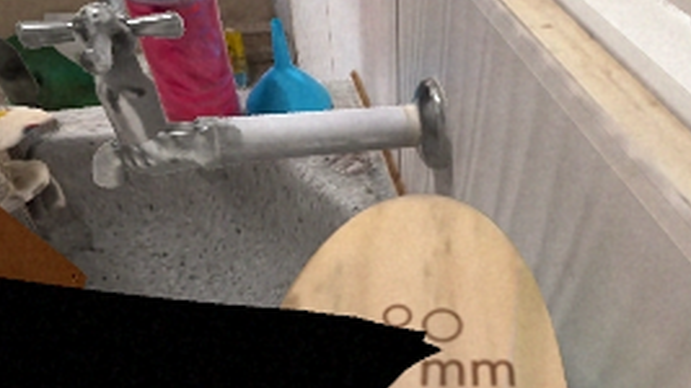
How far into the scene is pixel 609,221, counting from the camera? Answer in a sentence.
Pixel 609,221 appears at a camera distance of 6.2 in.
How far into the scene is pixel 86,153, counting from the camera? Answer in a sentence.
Pixel 86,153 appears at a camera distance of 21.5 in.
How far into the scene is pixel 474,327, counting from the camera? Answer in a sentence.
Pixel 474,327 appears at a camera distance of 5.2 in.
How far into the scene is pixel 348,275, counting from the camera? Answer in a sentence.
Pixel 348,275 appears at a camera distance of 5.9 in.
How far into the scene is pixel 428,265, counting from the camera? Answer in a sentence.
Pixel 428,265 appears at a camera distance of 5.9 in.
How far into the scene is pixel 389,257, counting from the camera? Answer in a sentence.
Pixel 389,257 appears at a camera distance of 6.0 in.
